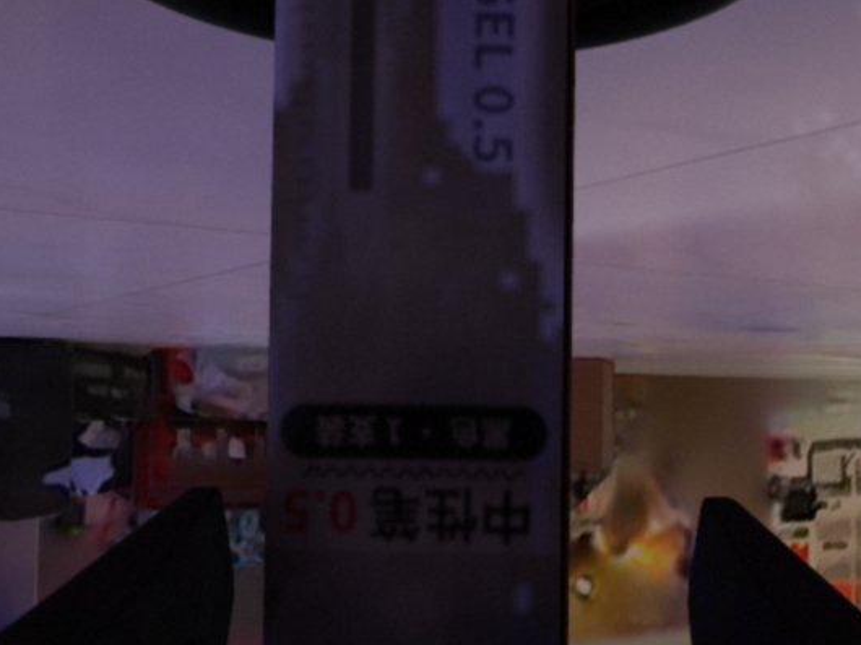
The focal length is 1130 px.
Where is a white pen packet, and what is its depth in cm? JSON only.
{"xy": [463, 497], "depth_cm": 11.9}
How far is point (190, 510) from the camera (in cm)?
10.4
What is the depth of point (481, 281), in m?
0.120
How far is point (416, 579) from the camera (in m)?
0.119
